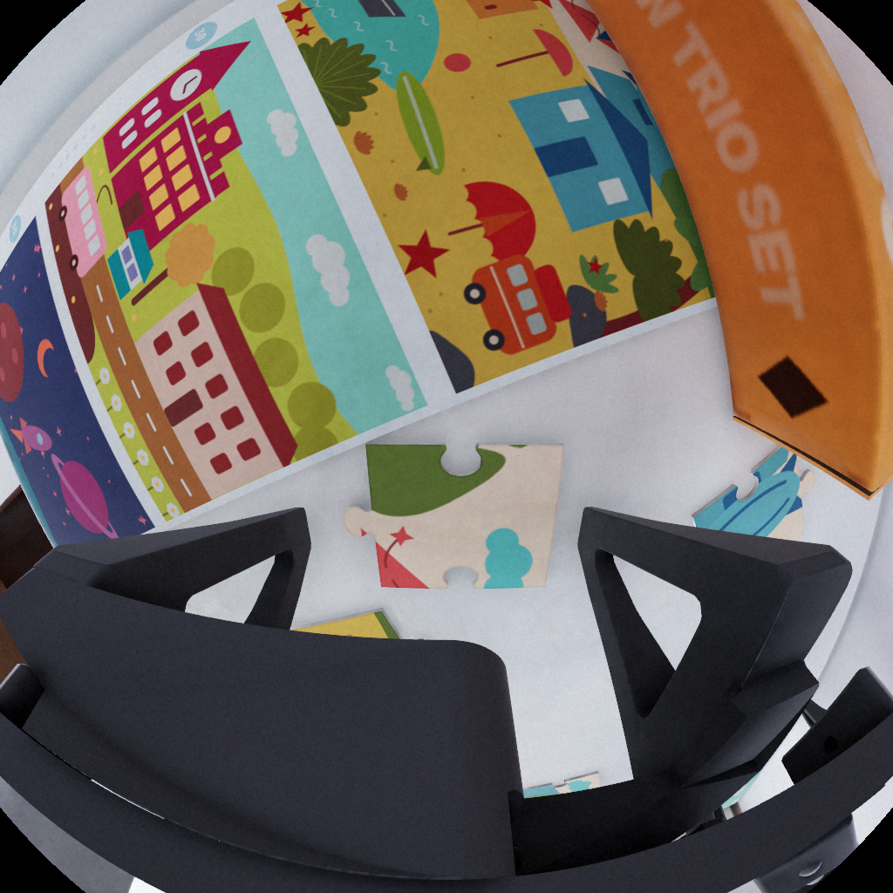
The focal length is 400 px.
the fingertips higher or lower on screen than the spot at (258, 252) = Lower.
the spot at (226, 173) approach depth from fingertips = 10 mm.
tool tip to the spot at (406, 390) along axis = 9 mm.
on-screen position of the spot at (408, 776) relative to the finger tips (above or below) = Below.
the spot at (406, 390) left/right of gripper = Left.
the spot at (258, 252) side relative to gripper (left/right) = Left.
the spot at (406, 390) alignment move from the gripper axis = Left by 11 mm and up by 40 mm.
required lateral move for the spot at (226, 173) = Left.
